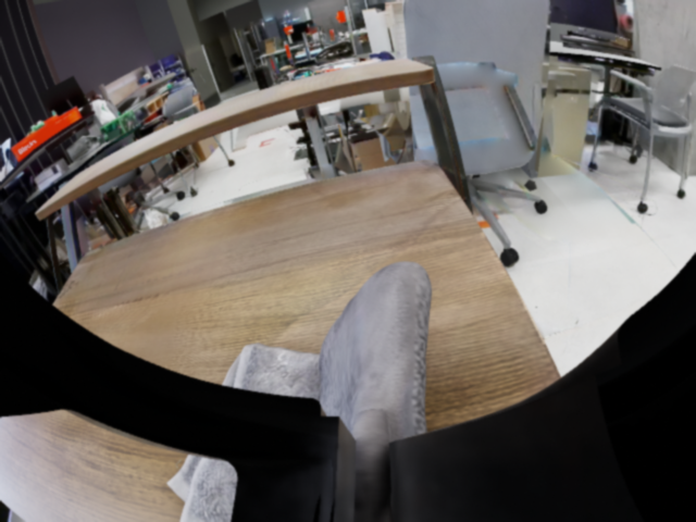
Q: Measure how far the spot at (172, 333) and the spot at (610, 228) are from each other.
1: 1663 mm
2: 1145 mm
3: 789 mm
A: 1
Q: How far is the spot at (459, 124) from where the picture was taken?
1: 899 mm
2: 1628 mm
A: 1
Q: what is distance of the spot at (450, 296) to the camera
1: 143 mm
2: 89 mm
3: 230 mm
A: 3
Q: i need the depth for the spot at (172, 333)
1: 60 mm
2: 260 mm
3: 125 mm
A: 2
